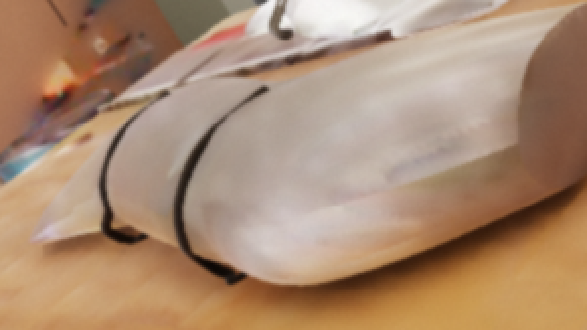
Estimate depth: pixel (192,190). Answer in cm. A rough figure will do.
27 centimeters
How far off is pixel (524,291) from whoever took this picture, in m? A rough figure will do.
0.20 meters
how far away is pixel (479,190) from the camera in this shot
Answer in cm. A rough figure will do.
21 centimeters
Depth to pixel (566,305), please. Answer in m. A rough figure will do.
0.19 meters
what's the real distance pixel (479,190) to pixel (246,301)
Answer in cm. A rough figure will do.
8 centimeters
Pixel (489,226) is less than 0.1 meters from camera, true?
no
